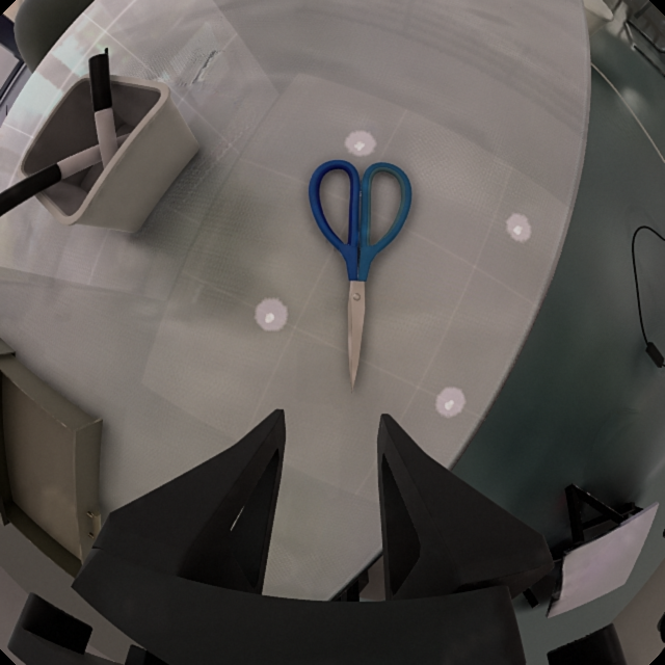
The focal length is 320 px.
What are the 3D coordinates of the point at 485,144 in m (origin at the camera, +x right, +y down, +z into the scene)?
(0.116, -0.142, 0.191)

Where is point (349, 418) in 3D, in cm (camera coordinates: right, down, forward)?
(1.1, 5.7, 20.6)

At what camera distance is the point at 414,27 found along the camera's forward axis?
0.604 ft

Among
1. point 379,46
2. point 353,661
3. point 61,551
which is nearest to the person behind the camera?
point 353,661

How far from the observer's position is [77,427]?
186 mm

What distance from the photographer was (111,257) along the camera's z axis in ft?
0.671

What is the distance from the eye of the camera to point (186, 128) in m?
0.164

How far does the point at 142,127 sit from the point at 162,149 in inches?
1.25

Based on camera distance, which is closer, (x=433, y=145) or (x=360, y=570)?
(x=433, y=145)

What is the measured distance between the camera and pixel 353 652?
27 millimetres

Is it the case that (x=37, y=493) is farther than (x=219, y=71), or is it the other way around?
(x=37, y=493)

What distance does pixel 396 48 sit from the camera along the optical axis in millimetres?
187

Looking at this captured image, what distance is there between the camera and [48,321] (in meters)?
0.210

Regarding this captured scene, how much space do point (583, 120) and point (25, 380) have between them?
0.579 meters

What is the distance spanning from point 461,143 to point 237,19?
0.813 ft

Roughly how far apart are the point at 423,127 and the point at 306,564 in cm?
35.8

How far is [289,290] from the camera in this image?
202 mm
